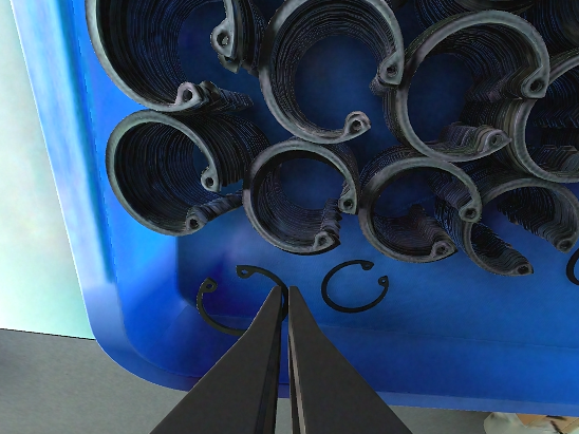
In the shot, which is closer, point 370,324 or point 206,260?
point 206,260

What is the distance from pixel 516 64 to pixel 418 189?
0.057m

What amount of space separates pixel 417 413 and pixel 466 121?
78.33 inches

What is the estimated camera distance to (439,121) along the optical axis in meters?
0.106

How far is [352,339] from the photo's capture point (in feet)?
0.511

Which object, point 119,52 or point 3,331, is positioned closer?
point 119,52

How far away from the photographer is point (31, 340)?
122.5 centimetres

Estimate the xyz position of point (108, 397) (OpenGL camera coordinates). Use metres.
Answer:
(-0.908, -0.910, -1.426)

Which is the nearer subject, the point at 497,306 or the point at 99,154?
the point at 99,154

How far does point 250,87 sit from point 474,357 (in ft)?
0.627

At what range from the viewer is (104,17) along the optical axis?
0.067 meters

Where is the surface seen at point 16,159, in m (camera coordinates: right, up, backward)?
(-0.111, 0.023, -0.117)

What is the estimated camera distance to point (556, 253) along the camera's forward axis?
137mm

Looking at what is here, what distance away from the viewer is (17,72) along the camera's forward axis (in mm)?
102

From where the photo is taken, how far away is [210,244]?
133mm

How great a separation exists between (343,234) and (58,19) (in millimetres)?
117

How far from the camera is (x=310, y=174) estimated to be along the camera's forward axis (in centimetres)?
11.7
